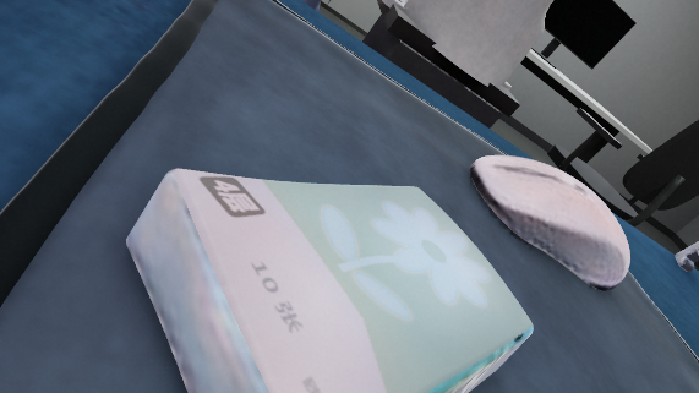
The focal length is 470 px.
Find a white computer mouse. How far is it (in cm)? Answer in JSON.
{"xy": [574, 233], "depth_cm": 22.1}
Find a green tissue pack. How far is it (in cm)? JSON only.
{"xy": [318, 361], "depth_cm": 6.8}
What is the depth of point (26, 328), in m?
0.065
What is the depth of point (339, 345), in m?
0.073
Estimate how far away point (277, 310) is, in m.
0.070
